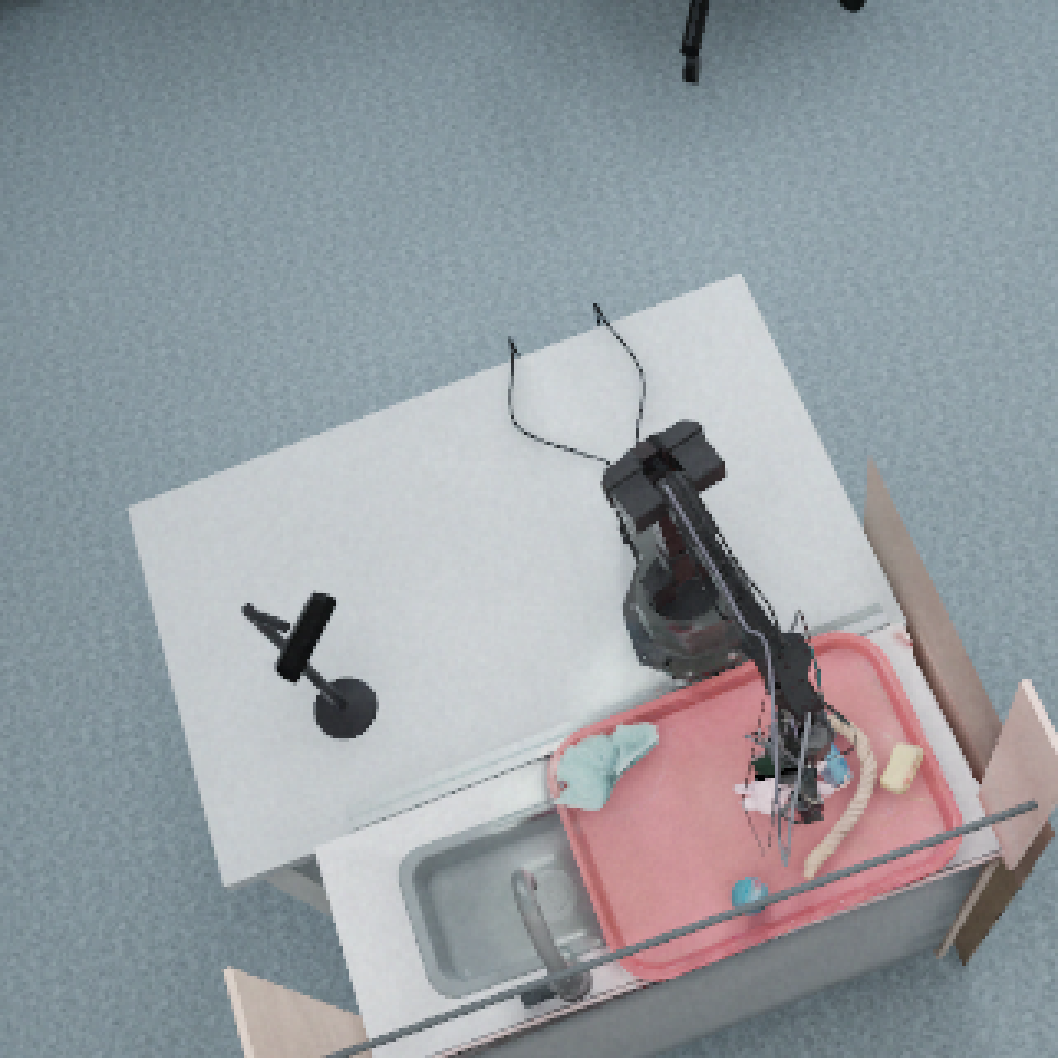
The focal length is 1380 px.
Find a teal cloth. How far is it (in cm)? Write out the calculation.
Location: (601, 772)
Edge pixels: (561, 803), (631, 725)
Span in the image = √((631 - 561)² + (803 - 725)²) = 105 px
True span ≈ 12.1 cm
Distance = focal length · true span / span in the image = 1380 · 12.1 / 105 = 159.0 cm
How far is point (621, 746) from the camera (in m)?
1.58
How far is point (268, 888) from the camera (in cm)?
237.8
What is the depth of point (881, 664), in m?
1.58
